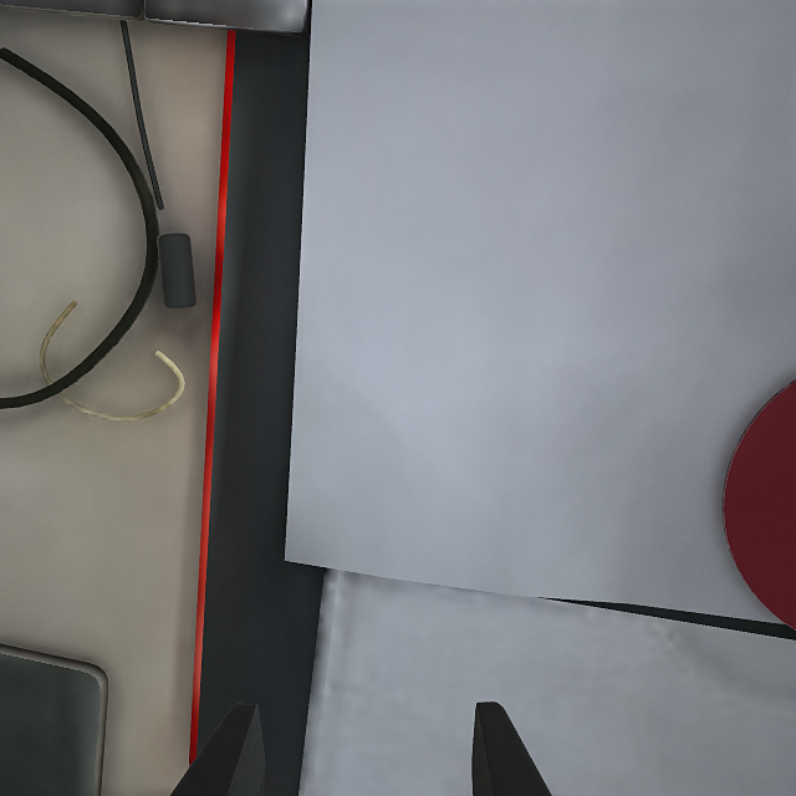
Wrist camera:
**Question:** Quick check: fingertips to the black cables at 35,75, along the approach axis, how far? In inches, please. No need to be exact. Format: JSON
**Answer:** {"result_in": 7}

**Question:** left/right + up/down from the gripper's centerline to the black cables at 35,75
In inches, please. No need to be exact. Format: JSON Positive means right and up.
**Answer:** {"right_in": -4, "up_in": 2}

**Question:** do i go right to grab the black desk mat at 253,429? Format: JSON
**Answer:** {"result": false}

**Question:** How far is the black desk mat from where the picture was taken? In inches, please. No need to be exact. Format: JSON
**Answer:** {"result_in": 10}

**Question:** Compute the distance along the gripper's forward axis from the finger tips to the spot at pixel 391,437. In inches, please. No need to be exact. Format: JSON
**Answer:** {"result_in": 5}

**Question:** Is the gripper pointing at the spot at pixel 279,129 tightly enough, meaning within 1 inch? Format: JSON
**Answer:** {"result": false}

